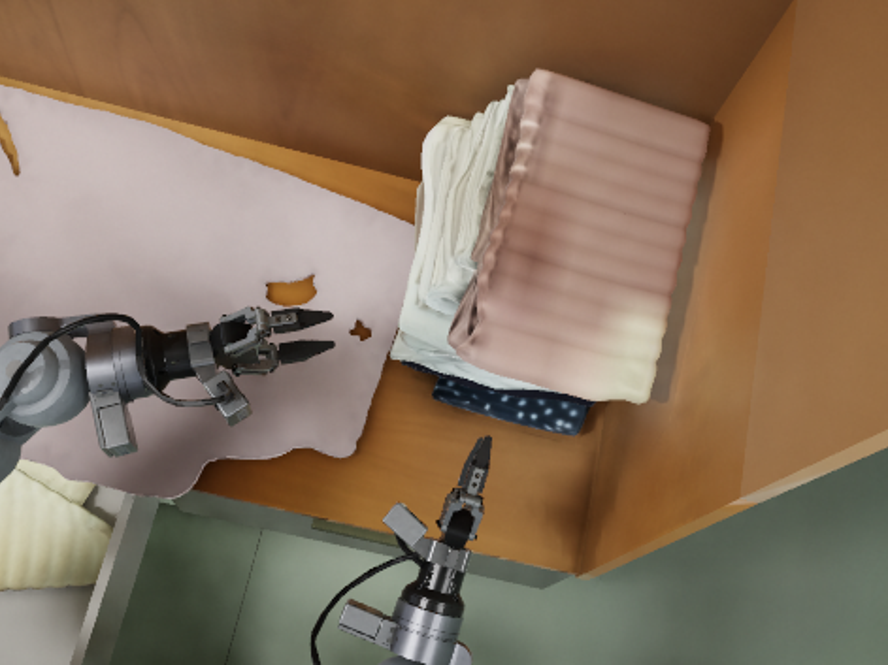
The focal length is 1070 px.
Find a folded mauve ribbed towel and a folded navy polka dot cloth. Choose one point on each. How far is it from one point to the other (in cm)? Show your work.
Folded mauve ribbed towel: at (555, 308), depth ≈ 120.2 cm
Folded navy polka dot cloth: at (538, 417), depth ≈ 153.2 cm
Difference across the image ≈ 15.1 cm
Depth difference = 153.2 − 120.2 = 33.0 cm
Total distance = √(difference across the image² + depth difference²) = √(15.1² + 33.0²) = 36.3 cm
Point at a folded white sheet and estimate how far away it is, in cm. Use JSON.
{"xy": [451, 283], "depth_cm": 129.1}
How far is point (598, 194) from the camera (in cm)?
122.8
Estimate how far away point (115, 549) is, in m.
1.47
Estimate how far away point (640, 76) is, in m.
1.31
